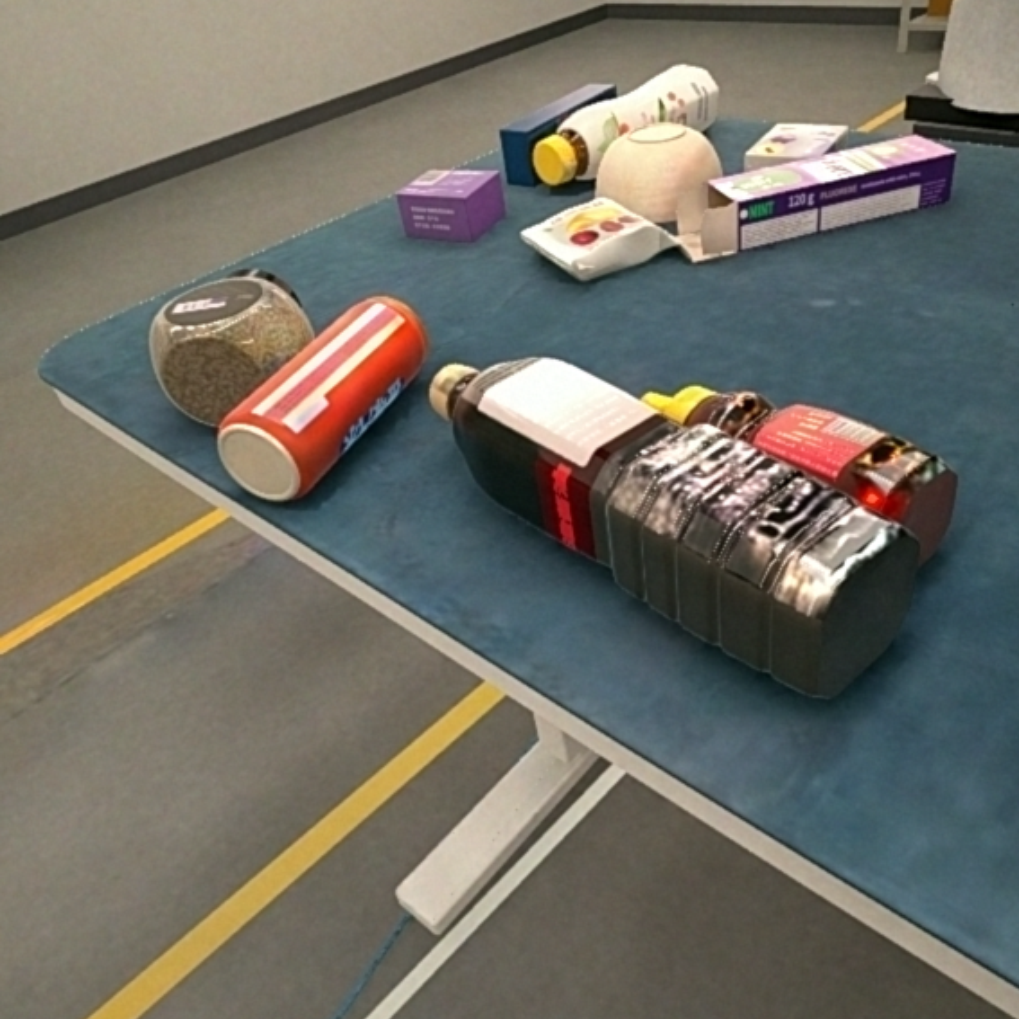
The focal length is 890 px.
I'd like the real length of the toothpaste box at pixel [719, 211], please. Reply in plain English.
Answer: Along its longest axis, the toothpaste box at pixel [719, 211] measures 21.6 cm.
I'd like the real length of the soy sauce bottle at pixel [725, 549], please. Reply in plain English.
Answer: Along its longest axis, the soy sauce bottle at pixel [725, 549] measures 23.2 cm.
The soy sauce bottle at pixel [725, 549] less wide than 20 cm? Write 1 for yes and 0 for no.
Answer: 1
the red can at pixel [387, 345], width
Reply in plain English.
Answer: The red can at pixel [387, 345] is roughly 5.5 cm across.
How wide must the gripper open to fit around the purple box at pixel [423, 203]? Reply in plain English.
Answer: The real-world width of the purple box at pixel [423, 203] is close to 9.2 cm.
Need the closer of the red can at pixel [387, 345] and the toothpaste box at pixel [719, 211] to the camera. Reply in plain English.
Answer: Between the red can at pixel [387, 345] and the toothpaste box at pixel [719, 211], the one more in the foreground is the red can.
